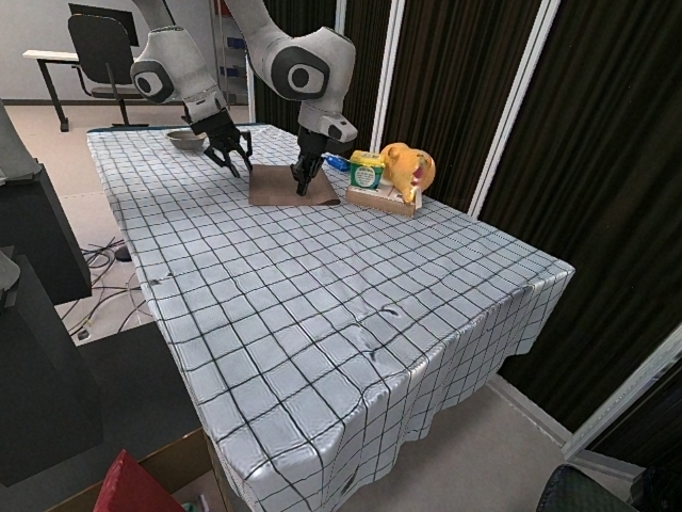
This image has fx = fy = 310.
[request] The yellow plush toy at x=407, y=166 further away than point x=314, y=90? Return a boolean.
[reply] True
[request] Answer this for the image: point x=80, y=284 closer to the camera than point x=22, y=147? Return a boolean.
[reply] False
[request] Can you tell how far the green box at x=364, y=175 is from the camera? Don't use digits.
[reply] Seven hundred sixty-eight millimetres.
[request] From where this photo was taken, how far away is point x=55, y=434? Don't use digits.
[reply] Five hundred forty-four millimetres.
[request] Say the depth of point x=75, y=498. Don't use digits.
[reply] Six hundred twelve millimetres.
